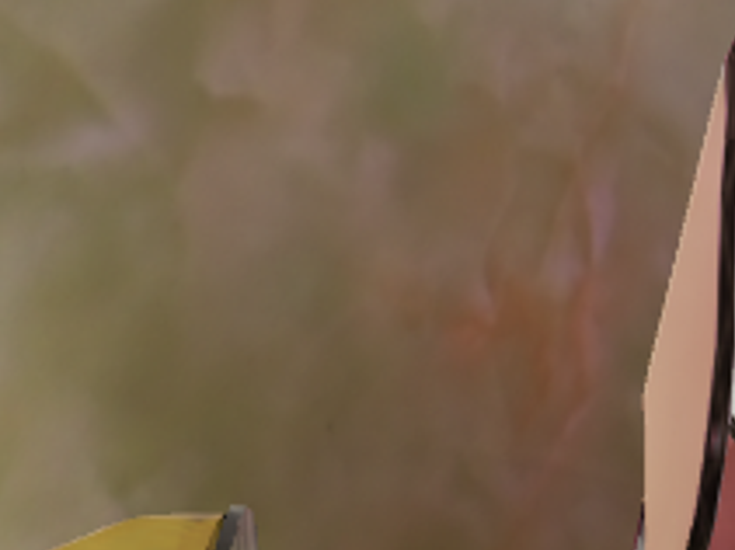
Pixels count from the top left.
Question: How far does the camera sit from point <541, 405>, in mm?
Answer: 253 mm

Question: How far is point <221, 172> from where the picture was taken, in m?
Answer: 0.225 m

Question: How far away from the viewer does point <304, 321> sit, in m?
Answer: 0.231 m

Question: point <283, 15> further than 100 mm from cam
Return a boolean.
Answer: true

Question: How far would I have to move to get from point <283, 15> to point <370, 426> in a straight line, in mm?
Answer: 53 mm

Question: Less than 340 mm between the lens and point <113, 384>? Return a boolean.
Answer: true

